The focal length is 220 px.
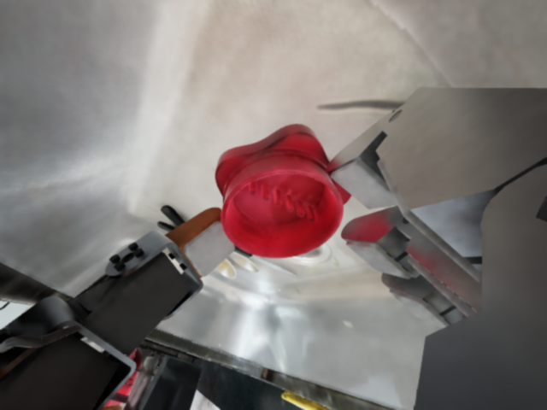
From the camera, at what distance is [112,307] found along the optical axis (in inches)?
3.40

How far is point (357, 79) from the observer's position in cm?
12.6

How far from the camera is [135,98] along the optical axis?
0.139 meters

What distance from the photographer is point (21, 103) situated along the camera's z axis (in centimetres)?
8.1

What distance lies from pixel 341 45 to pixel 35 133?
0.494 feet

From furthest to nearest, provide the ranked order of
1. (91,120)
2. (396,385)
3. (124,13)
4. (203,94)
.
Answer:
(396,385)
(203,94)
(91,120)
(124,13)

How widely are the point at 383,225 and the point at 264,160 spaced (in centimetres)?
6.5

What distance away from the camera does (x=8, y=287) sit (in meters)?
0.166

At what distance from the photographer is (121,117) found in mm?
141

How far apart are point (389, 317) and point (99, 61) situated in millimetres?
342

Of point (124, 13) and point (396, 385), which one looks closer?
point (124, 13)

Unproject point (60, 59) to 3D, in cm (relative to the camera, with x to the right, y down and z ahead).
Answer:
(-7.9, -5.4, 8.1)

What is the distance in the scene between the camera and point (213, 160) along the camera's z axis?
8.35 inches

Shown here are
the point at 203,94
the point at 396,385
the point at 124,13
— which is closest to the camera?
the point at 124,13

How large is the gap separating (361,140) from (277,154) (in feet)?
0.124

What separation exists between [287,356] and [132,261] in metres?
0.375

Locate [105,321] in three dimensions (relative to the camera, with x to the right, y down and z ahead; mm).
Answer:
(-65, 45, 85)

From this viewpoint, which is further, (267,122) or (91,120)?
(267,122)

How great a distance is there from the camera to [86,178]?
0.155 meters

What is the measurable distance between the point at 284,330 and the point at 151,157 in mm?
373

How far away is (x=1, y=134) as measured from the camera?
8.2 centimetres

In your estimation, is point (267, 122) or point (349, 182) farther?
point (267, 122)

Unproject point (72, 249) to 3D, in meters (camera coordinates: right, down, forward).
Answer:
(-0.211, 0.047, 0.230)
